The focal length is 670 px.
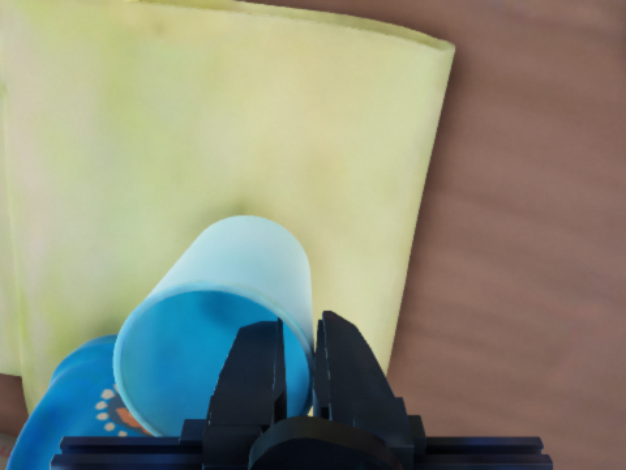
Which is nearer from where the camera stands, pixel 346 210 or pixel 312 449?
pixel 312 449

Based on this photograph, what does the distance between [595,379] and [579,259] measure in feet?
0.171

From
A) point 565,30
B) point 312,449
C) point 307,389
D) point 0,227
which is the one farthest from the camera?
point 0,227

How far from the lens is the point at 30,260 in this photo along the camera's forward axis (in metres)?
0.251

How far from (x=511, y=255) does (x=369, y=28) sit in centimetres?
9.5

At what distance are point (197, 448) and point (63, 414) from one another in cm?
10.5

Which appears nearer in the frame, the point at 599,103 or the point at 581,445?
the point at 599,103

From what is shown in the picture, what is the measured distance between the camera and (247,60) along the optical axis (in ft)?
0.709

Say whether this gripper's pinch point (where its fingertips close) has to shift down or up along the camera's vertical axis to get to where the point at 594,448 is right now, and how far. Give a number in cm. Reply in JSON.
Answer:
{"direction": "down", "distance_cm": 5.4}

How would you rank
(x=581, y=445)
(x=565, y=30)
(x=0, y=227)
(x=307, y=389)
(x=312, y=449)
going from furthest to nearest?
(x=581, y=445) → (x=0, y=227) → (x=565, y=30) → (x=307, y=389) → (x=312, y=449)

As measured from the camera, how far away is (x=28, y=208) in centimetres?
24.3

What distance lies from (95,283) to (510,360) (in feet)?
0.526

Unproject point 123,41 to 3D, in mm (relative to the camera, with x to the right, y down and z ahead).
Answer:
(-61, -62, 216)

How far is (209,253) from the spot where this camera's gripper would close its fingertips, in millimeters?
36

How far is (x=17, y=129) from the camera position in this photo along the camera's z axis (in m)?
0.231

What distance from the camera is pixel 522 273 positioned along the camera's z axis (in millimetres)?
246

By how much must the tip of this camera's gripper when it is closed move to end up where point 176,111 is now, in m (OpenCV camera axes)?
(-0.042, -0.072, 0.049)

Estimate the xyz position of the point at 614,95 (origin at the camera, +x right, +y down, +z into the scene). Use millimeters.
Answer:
(97, -45, 219)

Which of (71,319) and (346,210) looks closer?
(346,210)

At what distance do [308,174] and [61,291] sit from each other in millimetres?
106

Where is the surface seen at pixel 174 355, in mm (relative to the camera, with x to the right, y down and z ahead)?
(-40, 35, 193)

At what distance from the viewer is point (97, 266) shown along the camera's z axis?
248mm

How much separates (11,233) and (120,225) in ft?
0.149

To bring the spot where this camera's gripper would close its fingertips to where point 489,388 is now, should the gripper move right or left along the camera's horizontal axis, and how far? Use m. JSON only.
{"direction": "right", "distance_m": 0.072}

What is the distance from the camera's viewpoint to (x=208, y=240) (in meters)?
0.189

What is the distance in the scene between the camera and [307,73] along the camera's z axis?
21.5cm

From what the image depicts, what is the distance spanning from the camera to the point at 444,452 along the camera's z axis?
0.139 m
